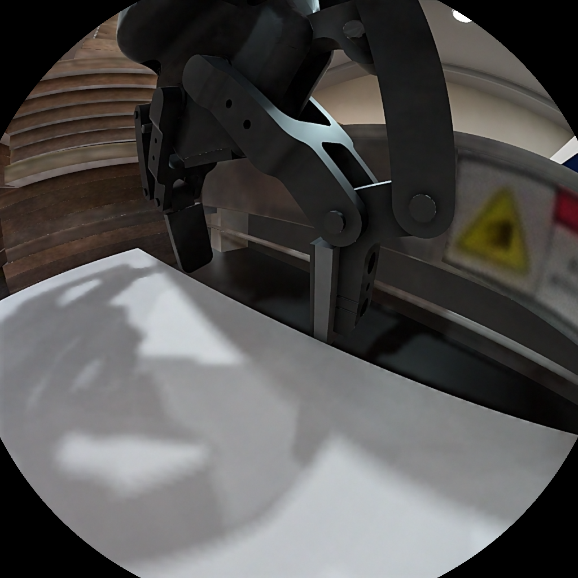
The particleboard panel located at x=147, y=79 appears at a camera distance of 4 in.
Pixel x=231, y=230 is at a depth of 7 in.
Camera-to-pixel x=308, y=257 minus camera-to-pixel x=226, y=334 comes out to 2 in.
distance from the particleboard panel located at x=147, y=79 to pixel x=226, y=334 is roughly 9 in
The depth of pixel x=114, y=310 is 3 in.
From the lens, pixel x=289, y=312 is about 6 in away.
